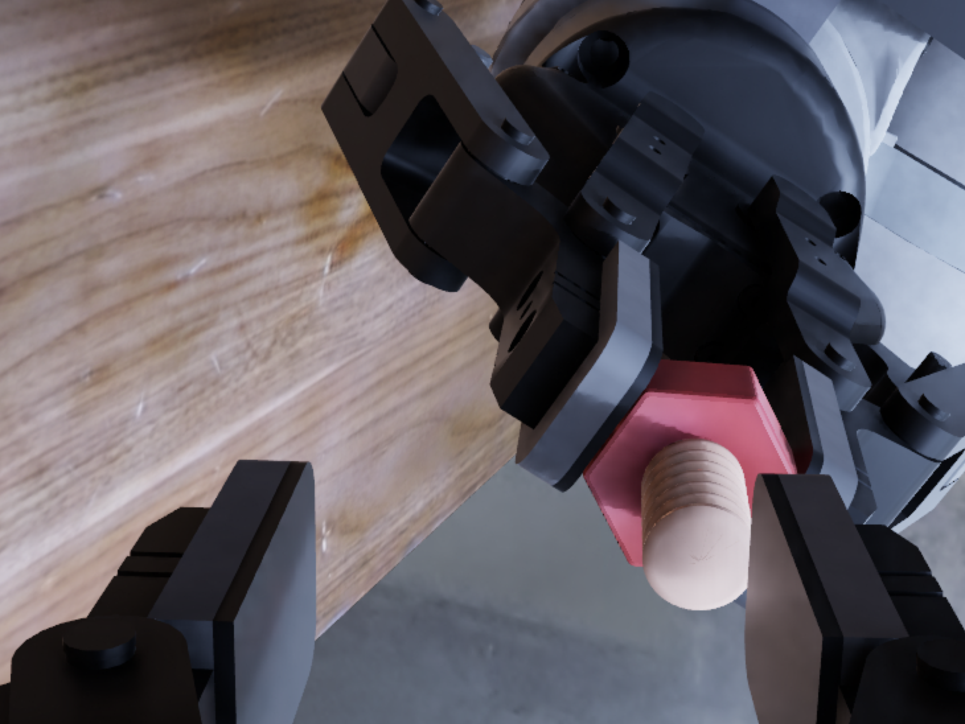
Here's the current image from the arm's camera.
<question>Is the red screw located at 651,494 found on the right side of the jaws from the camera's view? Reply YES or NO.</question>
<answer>YES.</answer>
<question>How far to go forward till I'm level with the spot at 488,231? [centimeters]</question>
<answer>About 7.9 cm.</answer>
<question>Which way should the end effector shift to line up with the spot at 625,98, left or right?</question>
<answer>Right.</answer>
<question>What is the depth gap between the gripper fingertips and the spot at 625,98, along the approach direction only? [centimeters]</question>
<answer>About 15.9 cm.</answer>
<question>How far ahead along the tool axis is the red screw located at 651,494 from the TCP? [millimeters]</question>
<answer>About 25 mm.</answer>
